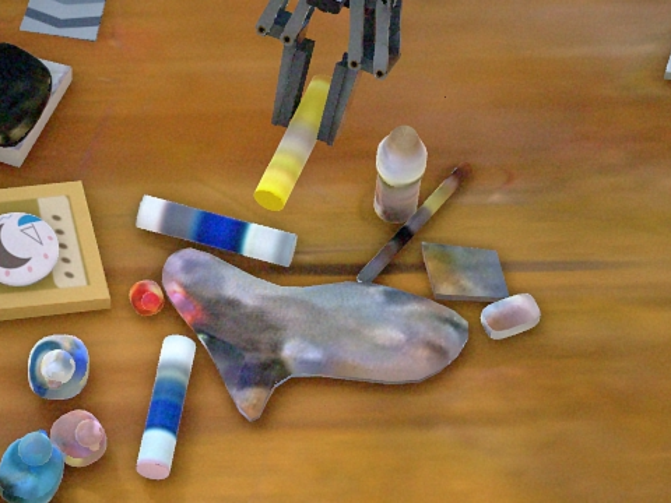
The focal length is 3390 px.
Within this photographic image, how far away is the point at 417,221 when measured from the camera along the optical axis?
2.37m

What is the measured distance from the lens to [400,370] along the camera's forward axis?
90.64 inches

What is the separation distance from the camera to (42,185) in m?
2.36

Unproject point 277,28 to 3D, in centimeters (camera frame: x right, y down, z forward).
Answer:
(-3.9, -14.9, 226.8)

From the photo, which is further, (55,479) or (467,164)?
(467,164)

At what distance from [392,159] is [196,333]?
7.02 inches

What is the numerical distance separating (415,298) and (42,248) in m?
0.26

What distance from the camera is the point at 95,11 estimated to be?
245.6 centimetres

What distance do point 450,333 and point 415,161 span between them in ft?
0.40

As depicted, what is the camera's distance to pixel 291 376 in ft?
7.54

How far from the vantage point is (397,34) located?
226.8cm

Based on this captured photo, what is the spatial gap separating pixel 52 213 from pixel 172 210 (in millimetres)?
83

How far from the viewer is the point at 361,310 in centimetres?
232.3

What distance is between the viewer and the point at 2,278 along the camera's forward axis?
7.579 feet

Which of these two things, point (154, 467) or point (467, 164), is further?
point (467, 164)

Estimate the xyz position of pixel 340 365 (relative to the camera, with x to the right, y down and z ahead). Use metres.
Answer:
(0.003, 0.077, 2.300)

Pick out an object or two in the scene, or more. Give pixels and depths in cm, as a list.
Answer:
- light blue toy [21, 463]: 223.1 cm
- small yellow box [66, 215]: 234.6 cm
- round printed badge [11, 252]: 231.8 cm
- flat grey tile [460, 268]: 235.2 cm
- yellow tube [292, 140]: 228.9 cm
